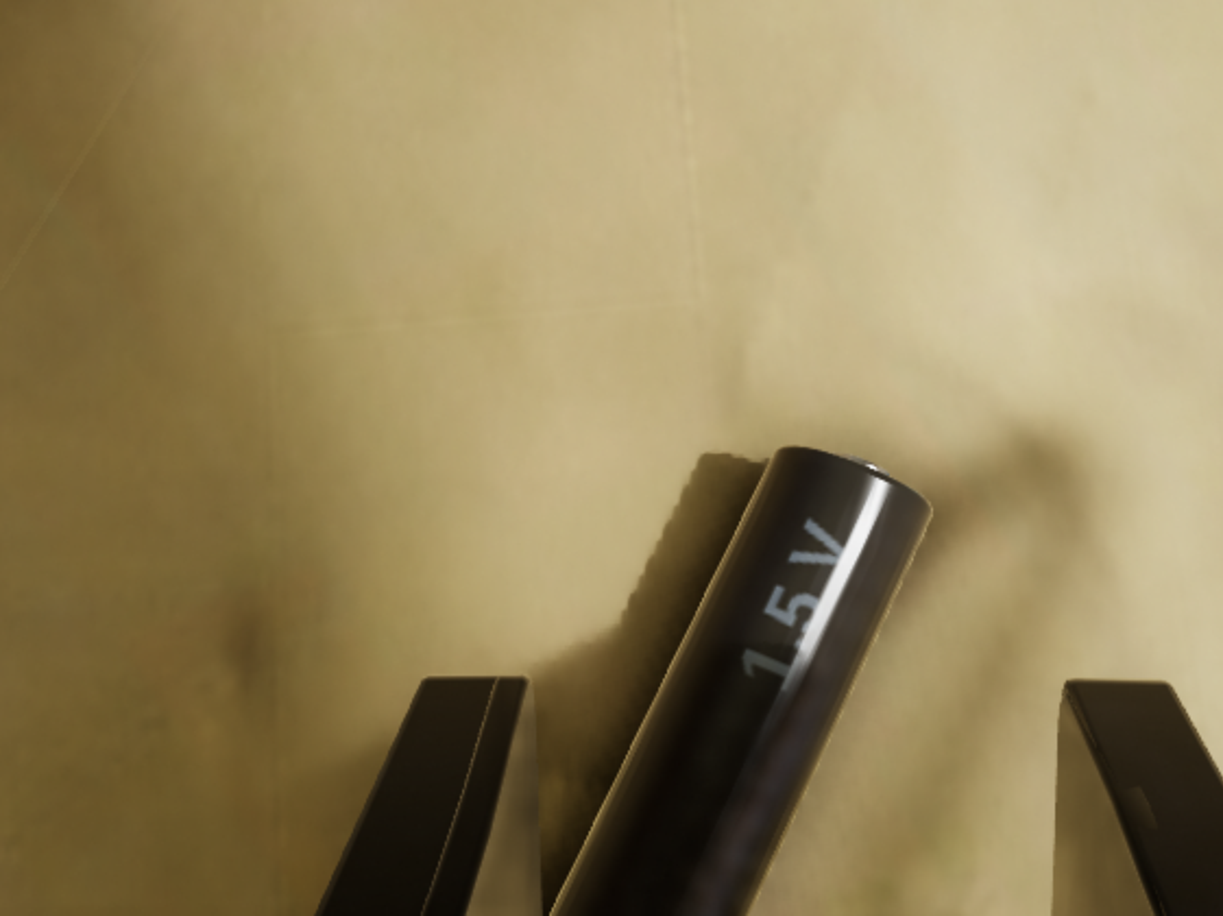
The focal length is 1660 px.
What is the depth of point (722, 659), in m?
0.137
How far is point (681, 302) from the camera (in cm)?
15.9
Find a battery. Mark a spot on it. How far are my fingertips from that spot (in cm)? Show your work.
Where the fingertips would meet: pixel (794, 799), depth ≈ 10.8 cm
Battery: pixel (722, 777), depth ≈ 13.4 cm
Ahead = object depth - fingertip depth = 13.4 - 10.8 = 2.6 cm
Right of the fingertips ≈ -0.5 cm
Down from the fingertips ≈ 0.6 cm
Distance = √(ahead² + right² + down²) = √(2.6² + (-0.5)² + 0.6²) = 2.7 cm
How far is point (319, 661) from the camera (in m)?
0.150
